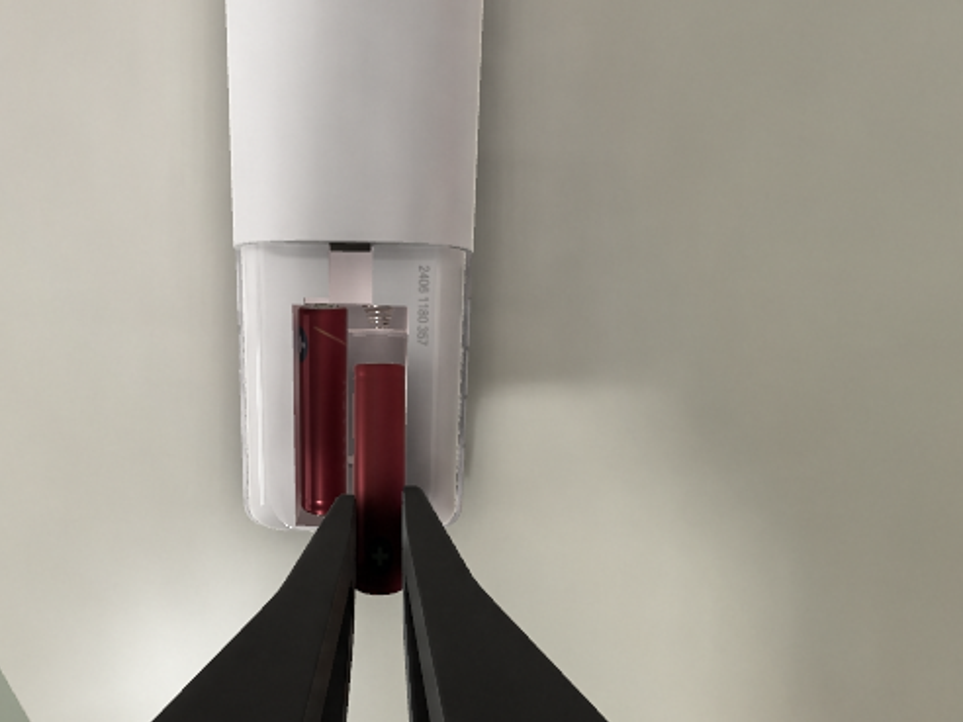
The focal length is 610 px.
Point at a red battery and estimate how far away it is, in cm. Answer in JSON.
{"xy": [380, 451], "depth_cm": 11.3}
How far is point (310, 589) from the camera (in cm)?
8.0
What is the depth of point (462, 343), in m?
0.129
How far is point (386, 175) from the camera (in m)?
0.108
